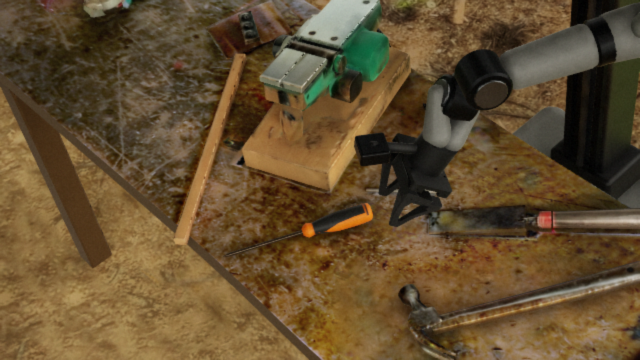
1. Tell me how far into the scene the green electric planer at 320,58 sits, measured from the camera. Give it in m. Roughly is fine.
1.7 m.
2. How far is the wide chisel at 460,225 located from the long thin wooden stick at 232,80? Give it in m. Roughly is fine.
0.5 m.
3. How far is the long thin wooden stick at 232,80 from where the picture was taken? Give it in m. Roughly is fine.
1.9 m.
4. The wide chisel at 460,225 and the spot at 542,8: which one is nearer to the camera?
The wide chisel at 460,225.
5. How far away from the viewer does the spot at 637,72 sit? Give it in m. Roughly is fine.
2.2 m.
